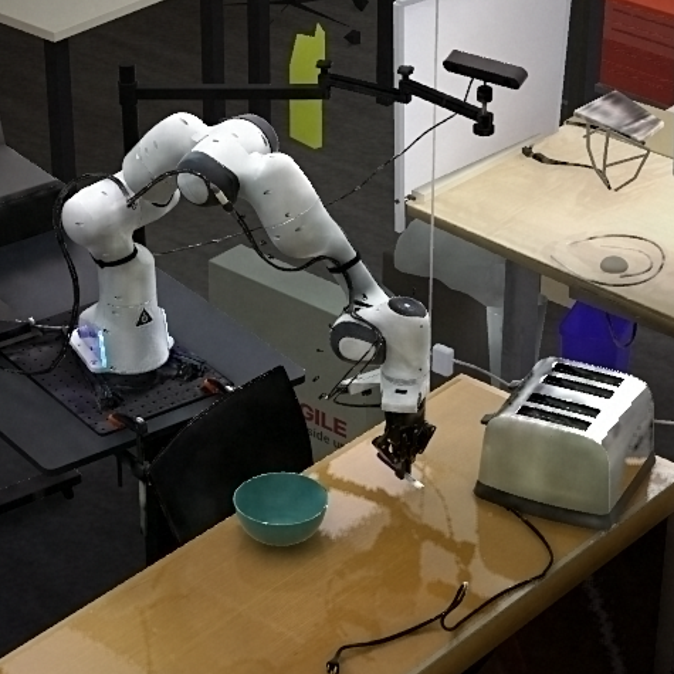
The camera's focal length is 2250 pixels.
**Question:** I need to know which of the spot at x=9, y=547 and the toaster at x=547, y=433 is farther from the camera.
**Answer:** The spot at x=9, y=547

**Question:** I need to know which of the black power cord at x=332, y=667 and the spot at x=670, y=643 is farther from the camera.
**Answer:** The spot at x=670, y=643

**Question:** From this vantage point, how far off is the spot at x=267, y=141? Measure in meters.
**Answer:** About 4.01 meters

